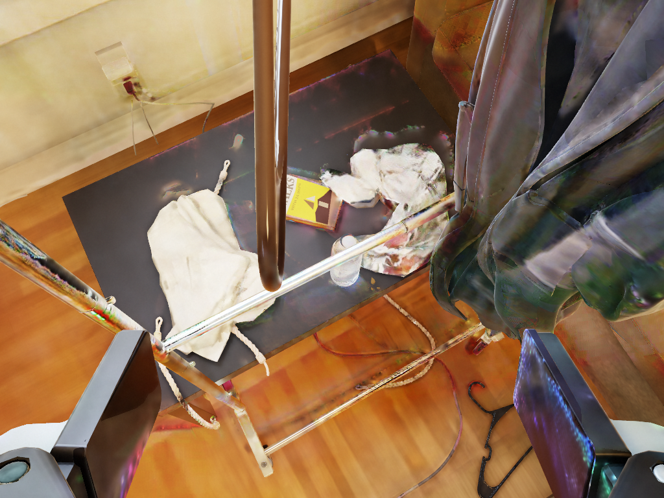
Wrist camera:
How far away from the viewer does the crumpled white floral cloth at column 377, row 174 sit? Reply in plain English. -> The camera sees the crumpled white floral cloth at column 377, row 174 at a depth of 1.25 meters.
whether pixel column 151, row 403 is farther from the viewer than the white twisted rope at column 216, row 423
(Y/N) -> N
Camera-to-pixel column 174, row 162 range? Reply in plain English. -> Pixel column 174, row 162 has a depth from the camera of 1.32 meters.
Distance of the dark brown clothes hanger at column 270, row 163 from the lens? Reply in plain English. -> Looking through the camera, the dark brown clothes hanger at column 270, row 163 is about 0.17 meters away.
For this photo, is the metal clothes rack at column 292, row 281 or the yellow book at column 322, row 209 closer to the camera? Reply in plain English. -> Looking at the metal clothes rack at column 292, row 281 and the yellow book at column 322, row 209, what sits nearer the lens is the metal clothes rack.
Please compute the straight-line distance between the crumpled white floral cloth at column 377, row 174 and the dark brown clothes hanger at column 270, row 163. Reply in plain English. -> Straight-line distance, the crumpled white floral cloth at column 377, row 174 to the dark brown clothes hanger at column 270, row 163: 1.10 meters.
